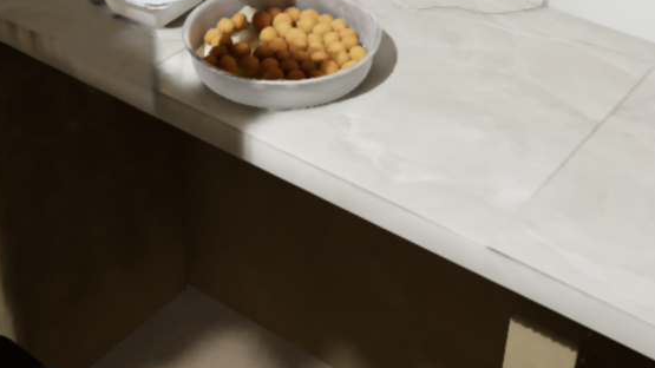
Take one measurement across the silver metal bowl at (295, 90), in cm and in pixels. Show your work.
Actual size ≈ 26.6 cm
Edge pixels: (185, 46), (378, 46)
Size in pixels = 378 - 185 = 193 px
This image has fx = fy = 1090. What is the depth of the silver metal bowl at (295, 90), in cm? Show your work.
Distance = focal length * actual size / size in pixels = 1090 * 26.6 / 193 = 150.2 cm
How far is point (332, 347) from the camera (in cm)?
239.0
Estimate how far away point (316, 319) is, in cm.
238.0
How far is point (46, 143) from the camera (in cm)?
204.5
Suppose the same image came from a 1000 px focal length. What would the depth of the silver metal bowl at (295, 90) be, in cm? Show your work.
Distance = focal length * actual size / size in pixels = 1000 * 26.6 / 193 = 137.8 cm
